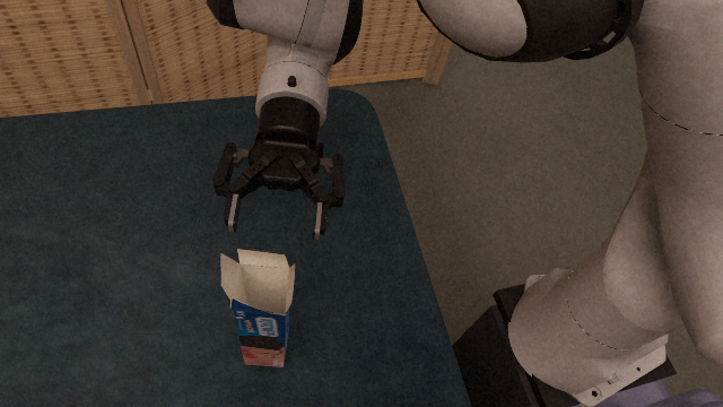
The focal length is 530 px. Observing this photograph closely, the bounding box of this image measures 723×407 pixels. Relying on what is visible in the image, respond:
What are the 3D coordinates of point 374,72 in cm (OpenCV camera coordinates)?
(4.6, -46.5, 188.5)

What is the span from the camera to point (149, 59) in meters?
1.319

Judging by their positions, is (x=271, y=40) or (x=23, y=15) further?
(x=23, y=15)

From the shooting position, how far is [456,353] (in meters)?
0.911

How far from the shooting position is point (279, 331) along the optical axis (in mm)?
548

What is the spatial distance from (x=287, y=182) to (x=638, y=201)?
362 millimetres

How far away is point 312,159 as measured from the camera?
618 millimetres

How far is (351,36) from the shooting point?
0.626m

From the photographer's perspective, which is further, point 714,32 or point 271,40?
point 271,40

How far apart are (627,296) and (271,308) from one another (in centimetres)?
38.5

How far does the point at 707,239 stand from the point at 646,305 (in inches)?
6.77

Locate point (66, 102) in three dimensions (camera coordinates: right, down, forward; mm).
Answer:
(-749, -256, 1343)

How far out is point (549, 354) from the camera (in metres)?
0.661

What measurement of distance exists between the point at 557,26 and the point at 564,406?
0.580 m

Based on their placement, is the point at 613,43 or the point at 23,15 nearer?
the point at 613,43

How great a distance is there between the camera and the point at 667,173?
0.361 metres

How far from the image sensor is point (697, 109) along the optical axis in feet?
0.947
